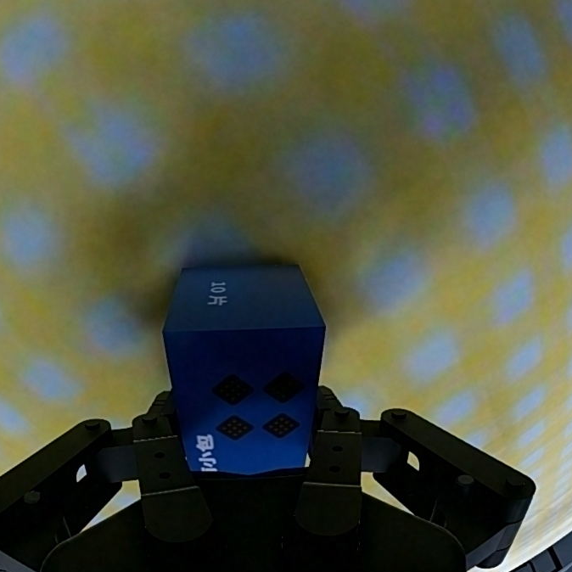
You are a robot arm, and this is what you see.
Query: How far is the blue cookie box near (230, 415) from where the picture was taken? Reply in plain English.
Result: Looking through the camera, the blue cookie box near (230, 415) is about 0.110 meters away.
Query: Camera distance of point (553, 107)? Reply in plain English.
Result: Point (553, 107) is at a depth of 0.124 meters.
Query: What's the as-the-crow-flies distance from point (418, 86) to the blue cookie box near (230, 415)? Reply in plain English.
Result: The segment joining point (418, 86) and the blue cookie box near (230, 415) has a length of 0.139 meters.
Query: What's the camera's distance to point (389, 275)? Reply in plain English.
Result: The range from the camera to point (389, 275) is 0.149 meters.
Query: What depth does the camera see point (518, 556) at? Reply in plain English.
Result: Point (518, 556) has a depth from the camera of 0.525 meters.
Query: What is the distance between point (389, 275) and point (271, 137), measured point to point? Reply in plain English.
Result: In the real scene, point (389, 275) and point (271, 137) are separated by 0.076 meters, point to point.
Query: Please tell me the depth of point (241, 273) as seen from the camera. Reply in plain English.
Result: From the lens, point (241, 273) is about 0.130 meters away.
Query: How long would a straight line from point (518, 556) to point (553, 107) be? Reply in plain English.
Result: The direct distance between point (518, 556) and point (553, 107) works out to 0.907 meters.
